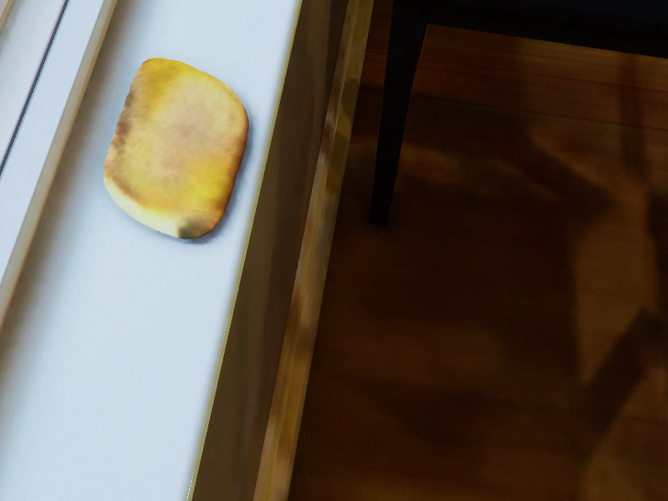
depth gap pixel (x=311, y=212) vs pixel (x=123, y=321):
1.2 m.
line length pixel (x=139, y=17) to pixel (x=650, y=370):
1.2 m.
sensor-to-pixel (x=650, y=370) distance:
1.7 m.
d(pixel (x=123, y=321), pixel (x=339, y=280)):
1.2 m.
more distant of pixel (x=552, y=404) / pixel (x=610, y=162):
Pixel (x=610, y=162).
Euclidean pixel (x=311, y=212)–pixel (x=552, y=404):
0.4 m.
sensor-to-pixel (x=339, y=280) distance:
1.8 m.
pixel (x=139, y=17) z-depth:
0.7 m.
